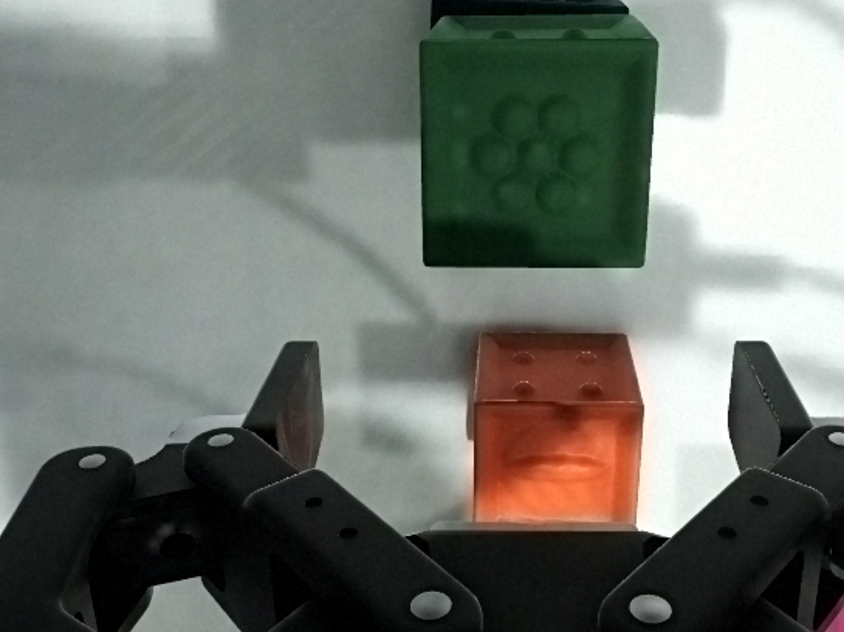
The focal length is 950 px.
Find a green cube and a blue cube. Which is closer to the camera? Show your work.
Green cube: at (522, 101), depth ≈ 21.7 cm
Blue cube: at (443, 3), depth ≈ 26.0 cm
Comparison: 21.7 < 26.0
Answer: green cube
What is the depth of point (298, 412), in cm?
17.7
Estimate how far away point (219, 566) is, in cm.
15.3
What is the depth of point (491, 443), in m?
0.31
